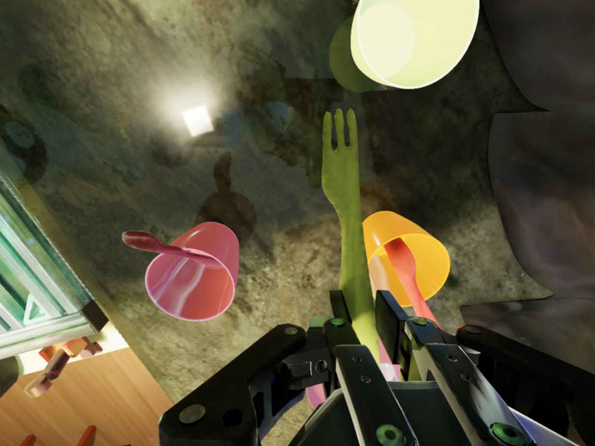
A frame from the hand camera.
- required vertical gripper shift to the yellow cup at (397, 8), wrist frame (cm; count up as positive): 20.9
- lateral move to align with the yellow cup at (397, 8) (cm; use signs: + is right): 5.1
- axial distance tip to the pink utensil (cm): 3.6
- the yellow cup at (397, 8) forward offset from fingertips along the approach axis (cm): 12.6
- L/R offset from the jaws to the pink utensil (cm; count right as positive): -13.2
